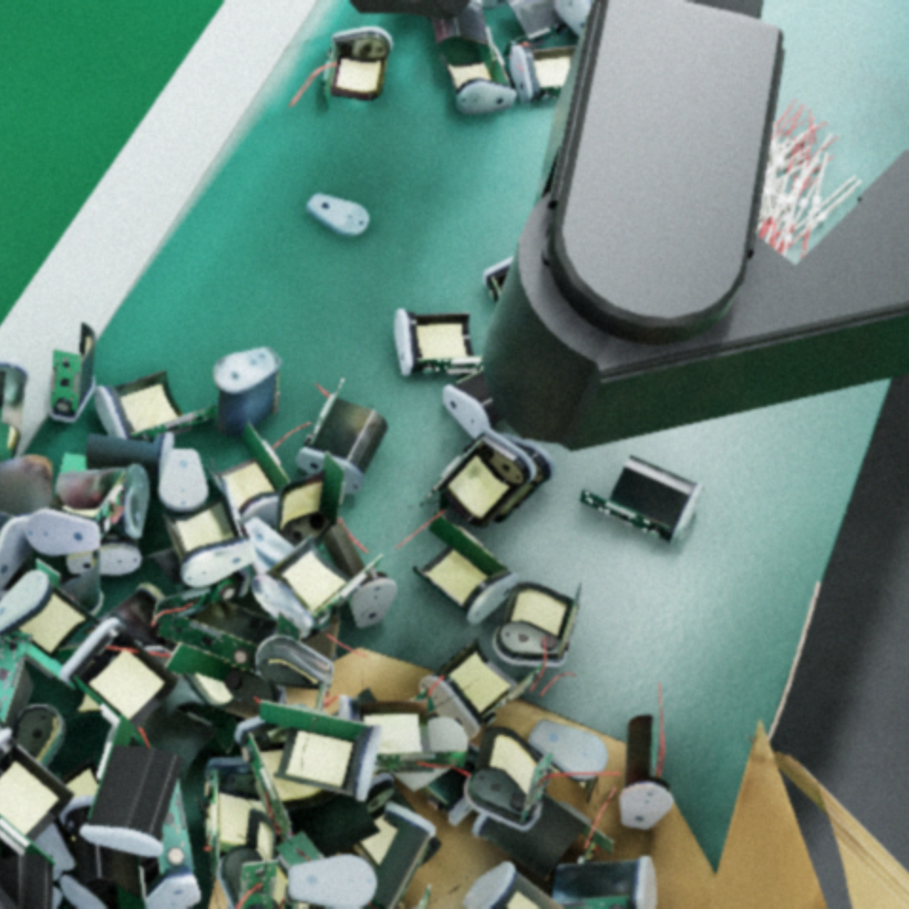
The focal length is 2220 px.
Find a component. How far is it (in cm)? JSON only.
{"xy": [347, 76], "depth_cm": 130.7}
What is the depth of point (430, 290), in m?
1.22
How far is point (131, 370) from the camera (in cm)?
116.5
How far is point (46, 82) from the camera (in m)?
1.31
